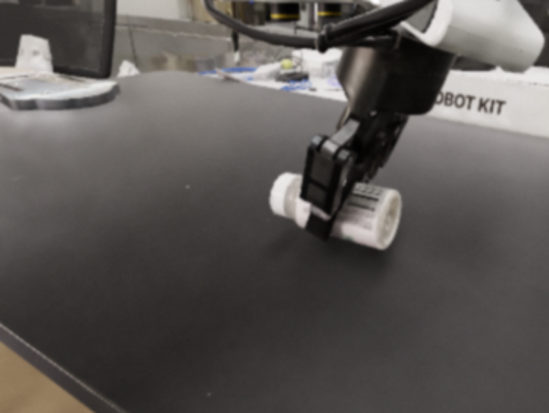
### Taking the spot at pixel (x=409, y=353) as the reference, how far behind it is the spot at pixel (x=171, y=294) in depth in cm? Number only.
7.3

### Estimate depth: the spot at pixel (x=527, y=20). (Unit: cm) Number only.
17.7

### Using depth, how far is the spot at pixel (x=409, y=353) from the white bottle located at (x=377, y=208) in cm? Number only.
10.6

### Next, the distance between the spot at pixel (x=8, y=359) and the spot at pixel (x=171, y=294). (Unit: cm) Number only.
119.3

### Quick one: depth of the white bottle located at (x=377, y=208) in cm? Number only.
29.9

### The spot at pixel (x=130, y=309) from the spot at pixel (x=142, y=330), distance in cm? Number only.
2.6

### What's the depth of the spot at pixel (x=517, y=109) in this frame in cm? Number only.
62.9

